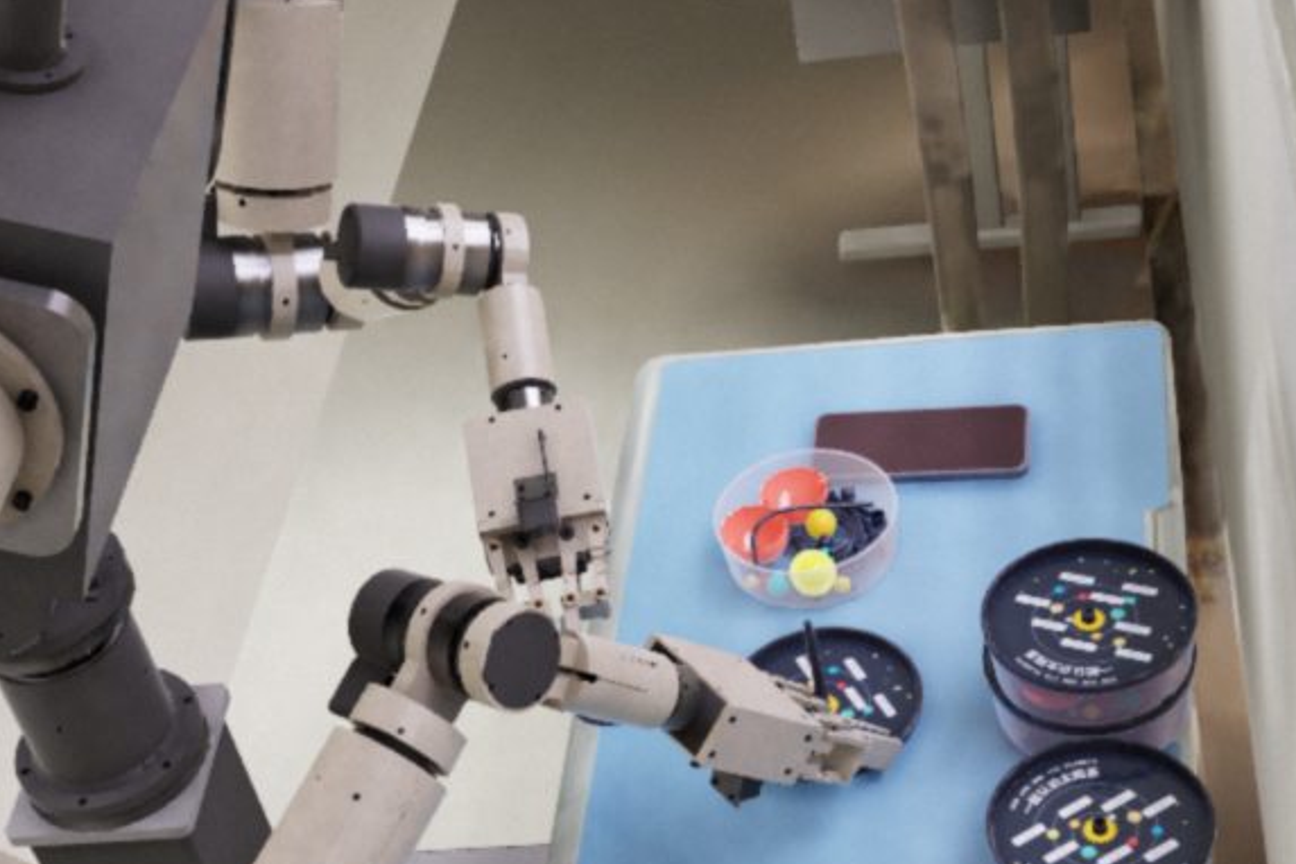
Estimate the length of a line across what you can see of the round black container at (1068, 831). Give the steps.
Real span ≈ 12.8 cm
Opposite edges: (986, 827), (1216, 827)
Span in the image = 1216 - 986 = 230 px
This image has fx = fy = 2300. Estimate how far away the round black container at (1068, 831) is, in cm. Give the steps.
Depth = focal length × real span / span in the image = 2300 × 12.8 / 230 = 128.0 cm
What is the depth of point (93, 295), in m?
1.174
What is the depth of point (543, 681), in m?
1.213
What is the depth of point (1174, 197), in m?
3.045
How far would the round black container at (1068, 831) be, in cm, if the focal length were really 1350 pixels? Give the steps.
Depth = focal length × real span / span in the image = 1350 × 12.8 / 230 = 75.1 cm
